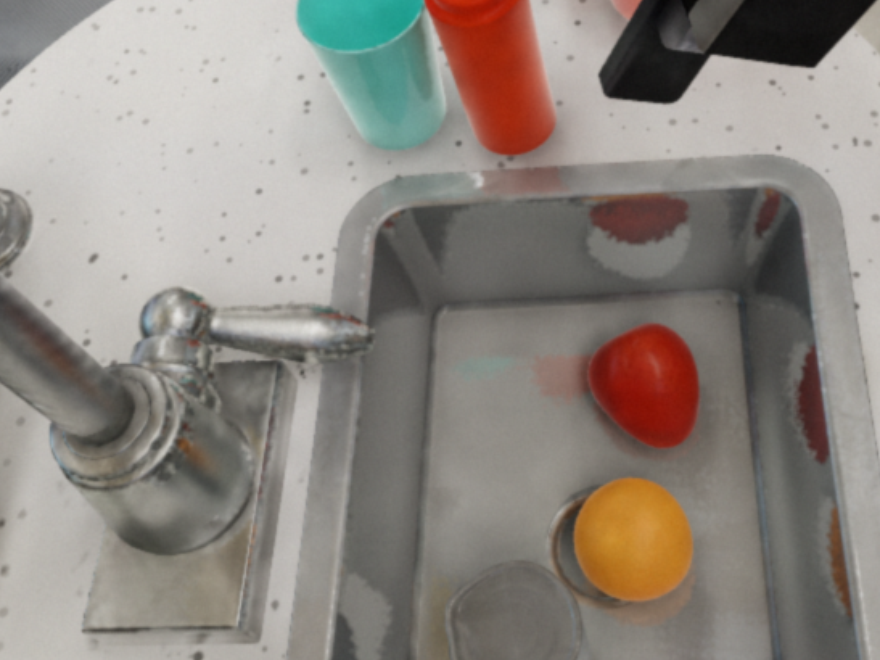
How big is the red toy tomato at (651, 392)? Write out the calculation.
Real size ~ 4.8 cm
Opposite edges: (622, 333), (678, 445)
Size in the image = sqrt((678 - 622)**2 + (445 - 333)**2) = 125 px
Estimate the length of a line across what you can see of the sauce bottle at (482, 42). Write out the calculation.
Real size ~ 3.3 cm
Opposite edges: (445, 55), (535, 25)
Size in the image = sqrt((535 - 445)**2 + (55 - 25)**2) = 95 px
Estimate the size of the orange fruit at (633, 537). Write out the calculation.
Real size ~ 4.1 cm
Opposite edges: (633, 478), (633, 600)
Size in the image = 600 - 478 = 122 px
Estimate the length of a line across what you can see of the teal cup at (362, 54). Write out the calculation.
Real size ~ 4.3 cm
Opposite edges: (318, 63), (434, 42)
Size in the image = sqrt((434 - 318)**2 + (63 - 42)**2) = 118 px
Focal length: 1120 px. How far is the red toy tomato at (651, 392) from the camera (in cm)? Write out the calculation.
Depth = focal length * real size / size in the image = 1120 * 4.8 / 125 = 43.0 cm
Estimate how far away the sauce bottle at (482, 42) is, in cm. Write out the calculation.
Depth = focal length * real size / size in the image = 1120 * 3.3 / 95 = 38.9 cm
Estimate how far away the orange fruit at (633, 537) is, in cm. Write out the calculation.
Depth = focal length * real size / size in the image = 1120 * 4.1 / 122 = 37.6 cm
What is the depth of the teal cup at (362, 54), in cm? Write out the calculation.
Depth = focal length * real size / size in the image = 1120 * 4.3 / 118 = 40.8 cm
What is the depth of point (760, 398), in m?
0.433
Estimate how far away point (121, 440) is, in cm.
30.8
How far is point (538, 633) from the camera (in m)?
0.347
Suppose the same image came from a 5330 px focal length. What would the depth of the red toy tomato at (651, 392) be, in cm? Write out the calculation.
Depth = focal length * real size / size in the image = 5330 * 4.8 / 125 = 204.7 cm
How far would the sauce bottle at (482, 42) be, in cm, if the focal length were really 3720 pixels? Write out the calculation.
Depth = focal length * real size / size in the image = 3720 * 3.3 / 95 = 129.2 cm
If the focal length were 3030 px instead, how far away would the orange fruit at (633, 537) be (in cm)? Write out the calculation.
Depth = focal length * real size / size in the image = 3030 * 4.1 / 122 = 101.8 cm
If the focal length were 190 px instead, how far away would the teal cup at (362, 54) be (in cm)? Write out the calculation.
Depth = focal length * real size / size in the image = 190 * 4.3 / 118 = 6.9 cm
